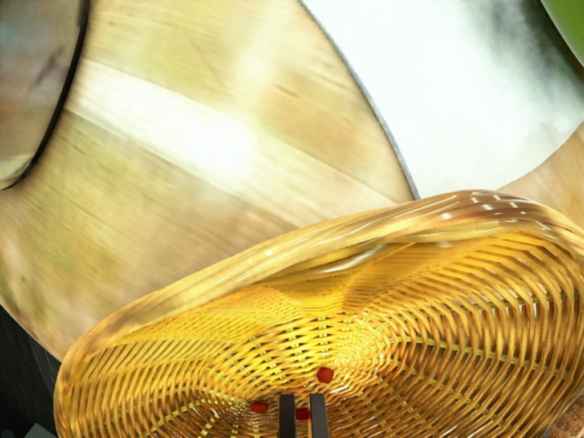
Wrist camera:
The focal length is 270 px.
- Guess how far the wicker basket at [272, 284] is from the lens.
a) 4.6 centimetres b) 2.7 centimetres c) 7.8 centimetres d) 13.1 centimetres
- a
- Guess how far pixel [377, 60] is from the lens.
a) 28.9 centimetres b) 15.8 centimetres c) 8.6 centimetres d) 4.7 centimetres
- c
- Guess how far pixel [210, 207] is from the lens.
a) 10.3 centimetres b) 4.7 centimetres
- a
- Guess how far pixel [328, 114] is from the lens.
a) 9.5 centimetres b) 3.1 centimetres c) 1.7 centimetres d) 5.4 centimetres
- a
